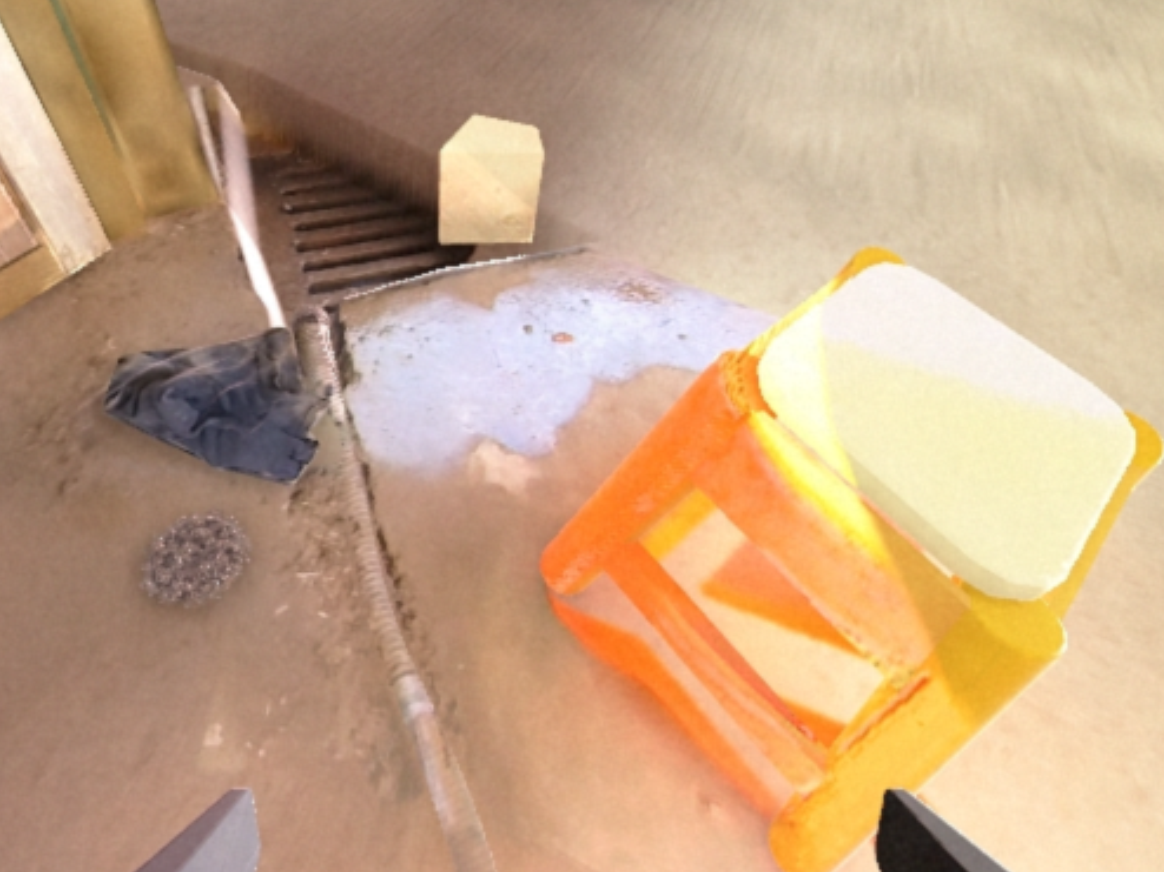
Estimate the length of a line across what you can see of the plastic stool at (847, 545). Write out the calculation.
True span ≈ 29.2 cm
Edges: (702, 685), (1048, 355)
Span in pixels = √((1048 − 702)² + (685 − 355)²) = 478 px
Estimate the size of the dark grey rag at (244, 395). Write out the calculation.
True span ≈ 20.0 cm
Edges: (117, 364), (322, 415)
Span in pixels = √((322 − 117)² + (415 − 364)²) = 211 px
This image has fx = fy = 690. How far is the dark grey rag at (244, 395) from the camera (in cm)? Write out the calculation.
Depth = focal length × true span ÷ span in pixels = 690 × 20.0 ÷ 211 = 65.4 cm
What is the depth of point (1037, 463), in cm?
35.3
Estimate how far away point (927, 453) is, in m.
0.347
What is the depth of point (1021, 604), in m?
0.317
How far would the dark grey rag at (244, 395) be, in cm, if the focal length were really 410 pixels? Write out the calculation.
Depth = focal length × true span ÷ span in pixels = 410 × 20.0 ÷ 211 = 38.9 cm
